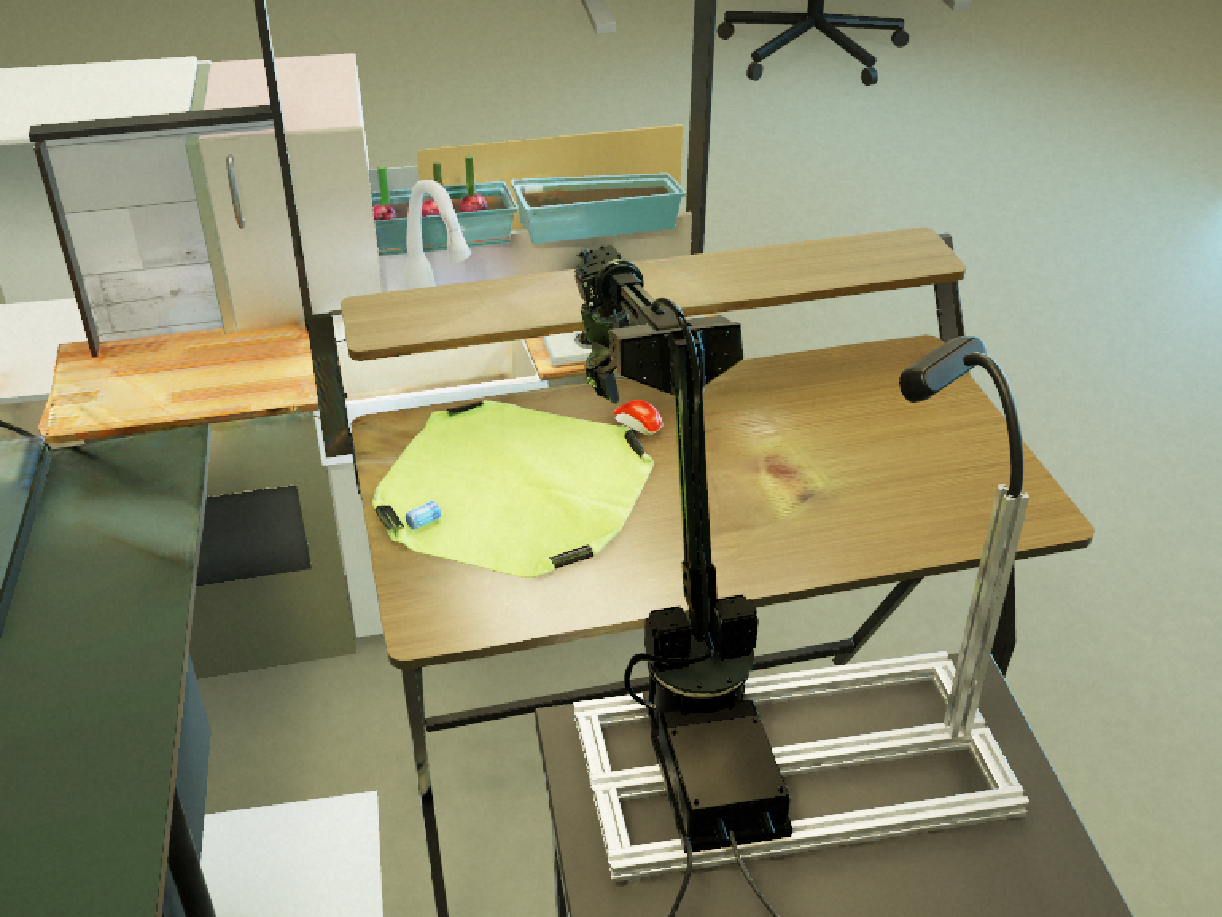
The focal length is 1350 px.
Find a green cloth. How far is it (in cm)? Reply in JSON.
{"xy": [500, 460], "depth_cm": 160.8}
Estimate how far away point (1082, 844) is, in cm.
119.2
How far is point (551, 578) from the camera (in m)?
1.449
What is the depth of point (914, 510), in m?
1.538
